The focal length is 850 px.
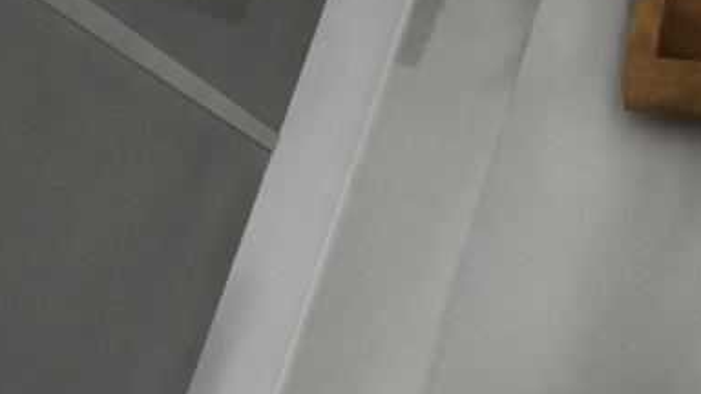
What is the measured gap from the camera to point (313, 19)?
7.16 inches

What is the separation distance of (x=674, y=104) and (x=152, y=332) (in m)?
0.165

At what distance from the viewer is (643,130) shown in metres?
0.254

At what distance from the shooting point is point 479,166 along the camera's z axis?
0.836 ft

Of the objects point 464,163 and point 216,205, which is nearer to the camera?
point 216,205

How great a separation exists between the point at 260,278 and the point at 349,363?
36 millimetres

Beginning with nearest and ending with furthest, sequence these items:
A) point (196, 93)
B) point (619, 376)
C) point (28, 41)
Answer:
point (28, 41)
point (196, 93)
point (619, 376)

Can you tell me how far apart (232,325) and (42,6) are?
3.13 inches

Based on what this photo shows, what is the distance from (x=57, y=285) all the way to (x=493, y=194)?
16.2cm

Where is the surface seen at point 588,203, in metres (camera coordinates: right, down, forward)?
(0.073, 0.002, 0.254)

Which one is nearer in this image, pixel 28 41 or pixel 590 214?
pixel 28 41

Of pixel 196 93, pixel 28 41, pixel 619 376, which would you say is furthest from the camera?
pixel 619 376

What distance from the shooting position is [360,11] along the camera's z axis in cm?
18.1

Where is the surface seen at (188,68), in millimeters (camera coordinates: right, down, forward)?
(-28, -22, 147)

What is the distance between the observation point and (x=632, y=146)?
0.254m

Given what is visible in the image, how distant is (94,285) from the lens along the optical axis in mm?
139

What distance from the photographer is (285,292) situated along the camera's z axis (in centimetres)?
17.1

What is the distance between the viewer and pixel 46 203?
0.410 ft

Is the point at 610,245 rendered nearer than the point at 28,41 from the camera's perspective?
No

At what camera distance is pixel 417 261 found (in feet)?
0.732

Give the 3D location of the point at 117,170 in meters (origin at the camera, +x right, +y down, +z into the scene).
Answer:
(-0.037, -0.004, 0.137)

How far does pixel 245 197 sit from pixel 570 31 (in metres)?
0.143

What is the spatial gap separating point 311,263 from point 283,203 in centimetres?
1.5
